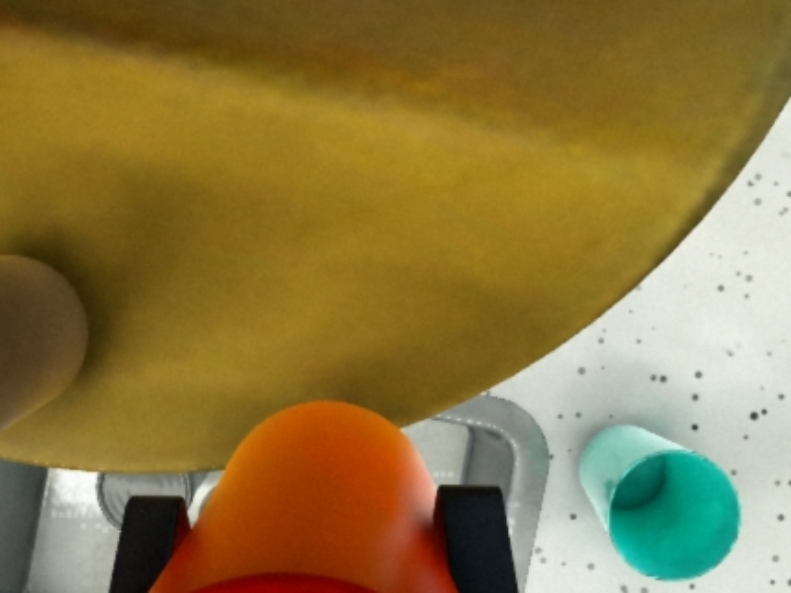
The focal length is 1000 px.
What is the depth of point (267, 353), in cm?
17.9
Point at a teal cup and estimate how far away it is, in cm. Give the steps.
Pixel: (698, 525)
Edges: (627, 426), (704, 574)
Span in the image = √((704 - 627)² + (574 - 426)²) = 167 px
Real span ≈ 6.7 cm
Distance = focal length × real span / span in the image = 1000 × 6.7 / 167 = 40.1 cm
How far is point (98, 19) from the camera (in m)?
0.177
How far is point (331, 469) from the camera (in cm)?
11.4
